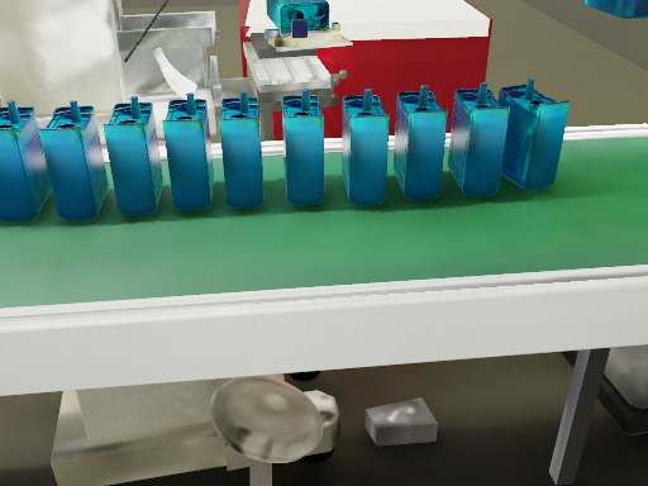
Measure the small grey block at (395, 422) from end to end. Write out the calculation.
True span: about 17.0 cm
Endpoints: (364, 427), (433, 418)
Span in the image = sqrt((433 - 364)^2 + (427 - 418)^2) = 70 px
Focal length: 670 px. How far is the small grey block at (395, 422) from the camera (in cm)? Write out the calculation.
Depth = focal length * true span / span in the image = 670 * 17.0 / 70 = 162.7 cm
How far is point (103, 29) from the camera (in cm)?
98.4
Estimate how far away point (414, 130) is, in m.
0.830
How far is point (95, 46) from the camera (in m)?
0.994
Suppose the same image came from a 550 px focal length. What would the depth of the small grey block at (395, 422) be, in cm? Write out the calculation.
Depth = focal length * true span / span in the image = 550 * 17.0 / 70 = 133.6 cm
